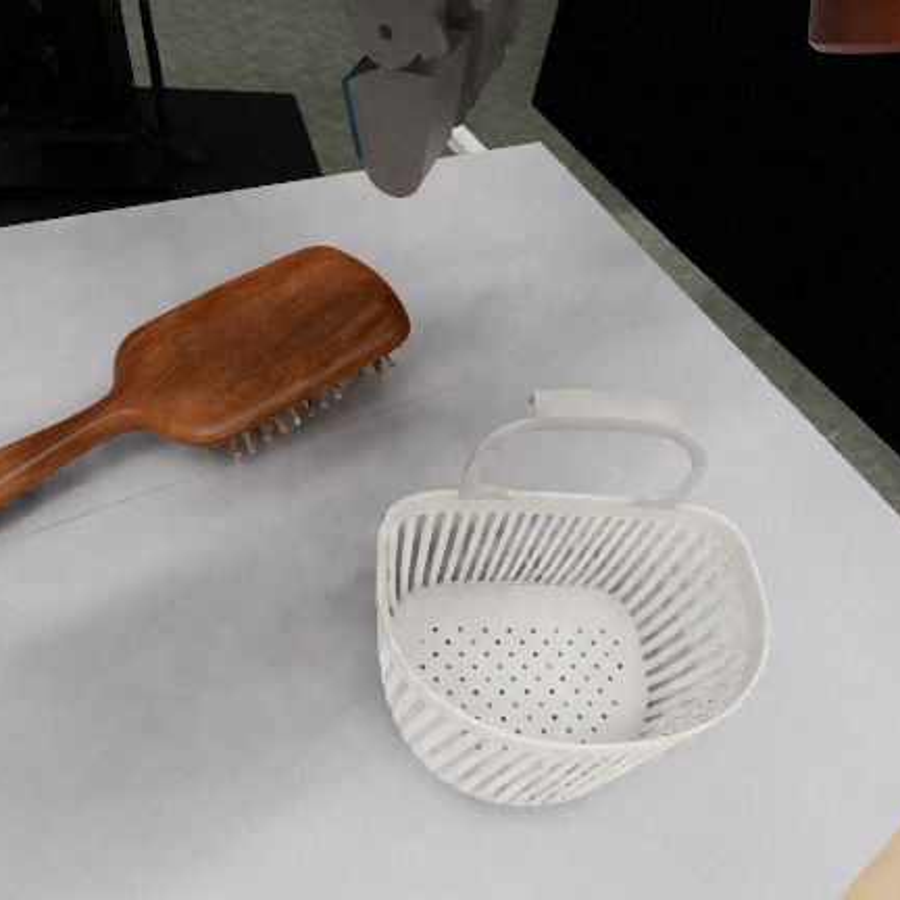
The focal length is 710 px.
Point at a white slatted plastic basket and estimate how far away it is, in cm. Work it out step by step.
Location: (432, 738)
Endpoints: (383, 685), (714, 510)
Apparent size = sqrt((714 - 383)^2 + (685 - 510)^2) = 374 px
True size: about 13.9 cm
Depth = focal length * true size / apparent size = 710 * 13.9 / 374 = 26.4 cm
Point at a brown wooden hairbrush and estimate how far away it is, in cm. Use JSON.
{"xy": [317, 330], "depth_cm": 33.8}
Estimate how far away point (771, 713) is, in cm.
33.4
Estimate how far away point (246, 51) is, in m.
1.66
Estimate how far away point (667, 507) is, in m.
0.27
